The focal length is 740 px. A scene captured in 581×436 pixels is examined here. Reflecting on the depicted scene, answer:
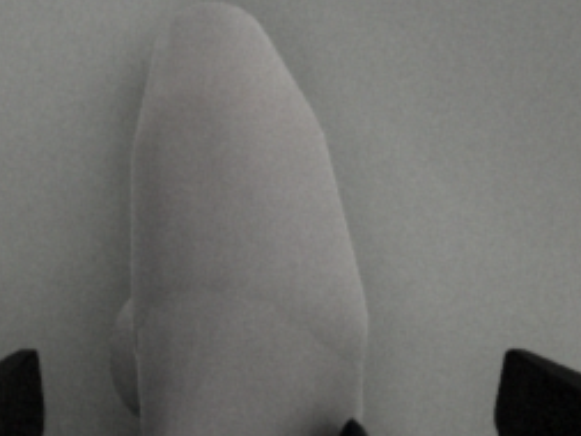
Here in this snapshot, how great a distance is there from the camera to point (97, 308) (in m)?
0.15

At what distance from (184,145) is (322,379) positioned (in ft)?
0.14

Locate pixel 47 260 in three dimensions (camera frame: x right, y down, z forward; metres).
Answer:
(-0.052, 0.009, 0.155)

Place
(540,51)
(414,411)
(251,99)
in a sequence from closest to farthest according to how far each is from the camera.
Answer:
(251,99) < (414,411) < (540,51)

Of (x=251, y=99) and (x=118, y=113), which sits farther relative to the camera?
(x=118, y=113)

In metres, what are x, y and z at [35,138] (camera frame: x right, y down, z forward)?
(-0.058, -0.018, 0.164)

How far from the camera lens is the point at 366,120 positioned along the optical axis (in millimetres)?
175

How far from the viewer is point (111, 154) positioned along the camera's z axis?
0.541ft

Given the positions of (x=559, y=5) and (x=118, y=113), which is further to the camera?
(x=559, y=5)

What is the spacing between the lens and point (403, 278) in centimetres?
16.2

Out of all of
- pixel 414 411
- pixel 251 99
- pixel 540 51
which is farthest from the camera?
pixel 540 51

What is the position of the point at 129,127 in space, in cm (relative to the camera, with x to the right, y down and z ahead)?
(-3.7, -2.1, 16.8)

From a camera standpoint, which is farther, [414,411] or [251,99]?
[414,411]

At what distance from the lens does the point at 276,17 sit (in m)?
0.18

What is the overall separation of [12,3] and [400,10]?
9.6 centimetres

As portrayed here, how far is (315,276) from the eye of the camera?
0.350 ft

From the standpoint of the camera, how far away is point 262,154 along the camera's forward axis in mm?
115

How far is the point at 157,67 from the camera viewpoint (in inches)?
5.50

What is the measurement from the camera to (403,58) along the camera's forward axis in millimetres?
181

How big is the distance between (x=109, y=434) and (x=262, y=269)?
63mm

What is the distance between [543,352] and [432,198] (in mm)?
39

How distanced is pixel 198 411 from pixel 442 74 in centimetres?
11.6

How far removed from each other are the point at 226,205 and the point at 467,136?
85 millimetres
